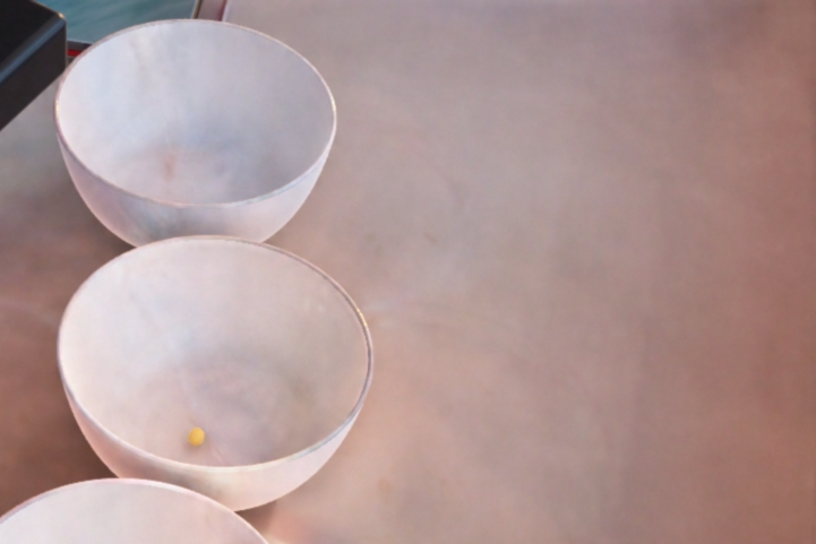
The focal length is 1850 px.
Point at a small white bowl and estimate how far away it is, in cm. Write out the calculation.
Position in the image: (288, 372)
Opposite edges: (60, 321), (359, 410)
Size in the image = √((359 - 60)² + (410 - 321)²) = 312 px
Actual size ≈ 11.8 cm
Distance = focal length · actual size / size in the image = 1850 · 11.8 / 312 = 70.0 cm
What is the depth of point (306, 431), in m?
0.728
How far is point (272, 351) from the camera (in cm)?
74.6
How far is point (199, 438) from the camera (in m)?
0.722
